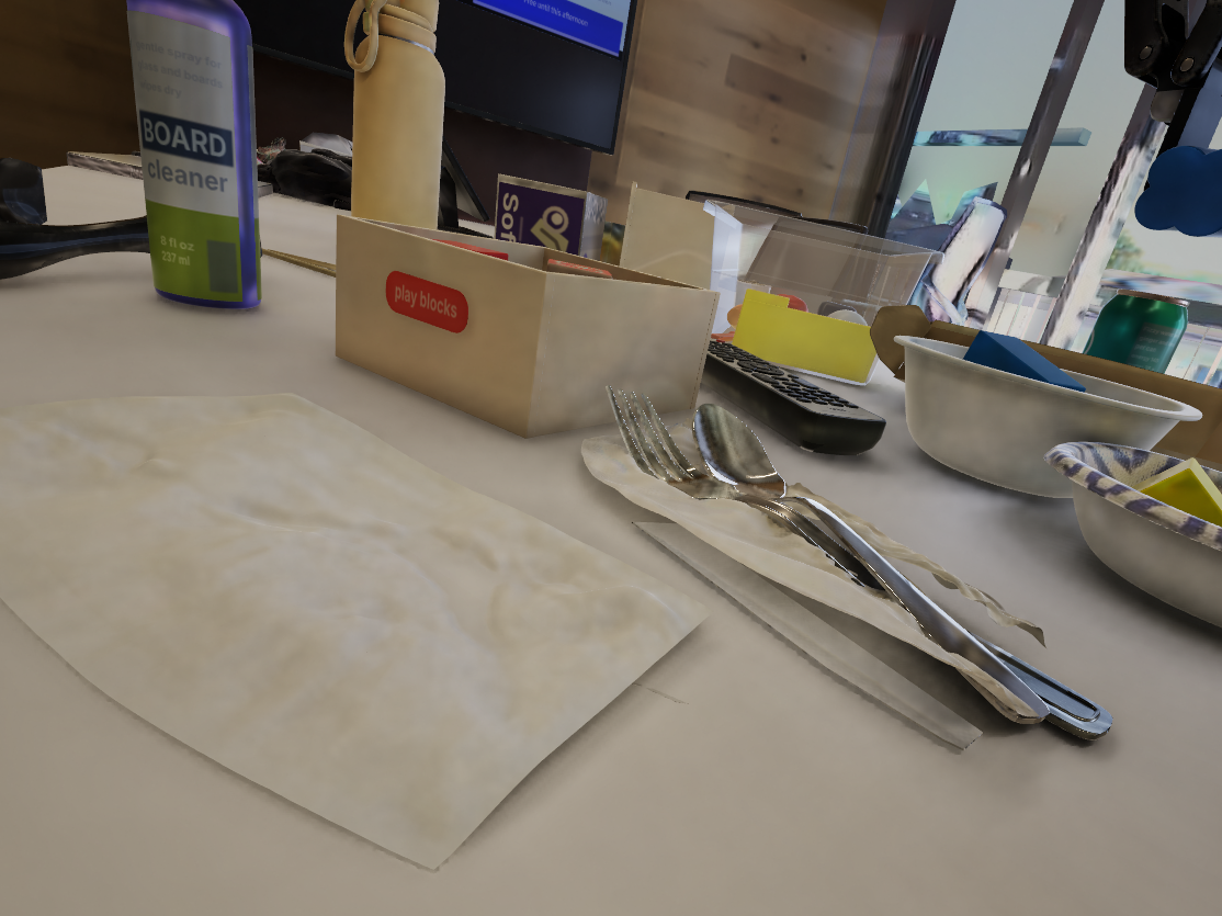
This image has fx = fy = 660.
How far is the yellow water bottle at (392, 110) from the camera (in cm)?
66.0
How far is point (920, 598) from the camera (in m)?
0.18
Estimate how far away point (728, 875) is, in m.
0.10
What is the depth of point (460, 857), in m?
0.09
